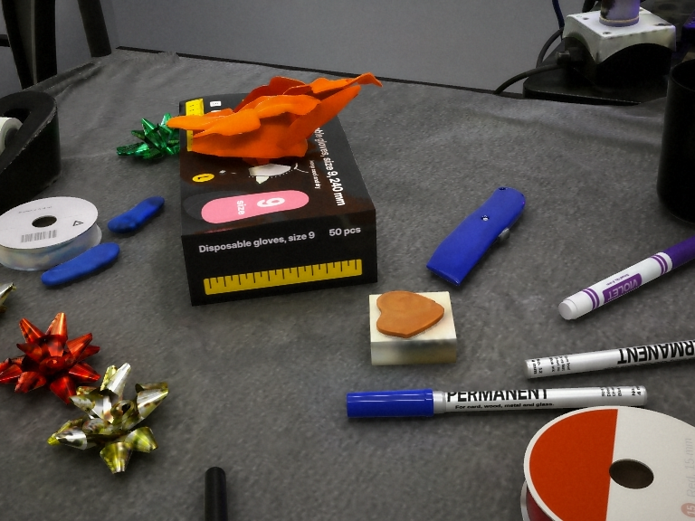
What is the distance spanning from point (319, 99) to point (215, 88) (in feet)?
1.105

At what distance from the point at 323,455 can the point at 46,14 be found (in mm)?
827

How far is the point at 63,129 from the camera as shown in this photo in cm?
92.3

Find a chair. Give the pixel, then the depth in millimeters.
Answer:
[28, 43], 1465 millimeters

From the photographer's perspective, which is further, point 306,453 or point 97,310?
point 97,310

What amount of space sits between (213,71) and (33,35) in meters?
0.279

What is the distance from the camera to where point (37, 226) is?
724 millimetres

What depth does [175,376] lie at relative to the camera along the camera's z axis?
0.571 metres

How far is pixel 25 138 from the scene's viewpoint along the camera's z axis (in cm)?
77.1

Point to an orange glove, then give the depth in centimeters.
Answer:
(241,133), 66.5 centimeters

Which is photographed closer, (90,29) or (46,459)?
(46,459)

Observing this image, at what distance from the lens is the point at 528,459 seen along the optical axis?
1.513 feet

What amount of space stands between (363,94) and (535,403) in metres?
0.506

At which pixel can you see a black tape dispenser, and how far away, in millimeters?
[22,149], 761 millimeters

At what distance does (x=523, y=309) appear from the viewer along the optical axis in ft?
2.019

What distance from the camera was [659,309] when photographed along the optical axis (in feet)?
2.001

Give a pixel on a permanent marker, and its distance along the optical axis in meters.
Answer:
(522, 401), 0.522 meters

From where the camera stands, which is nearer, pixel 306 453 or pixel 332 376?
pixel 306 453

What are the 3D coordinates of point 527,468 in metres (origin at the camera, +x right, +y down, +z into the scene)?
(0.086, 0.101, 0.455)

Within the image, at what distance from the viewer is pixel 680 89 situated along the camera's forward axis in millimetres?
650

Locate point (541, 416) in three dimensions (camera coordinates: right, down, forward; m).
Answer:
(0.108, 0.087, 0.525)
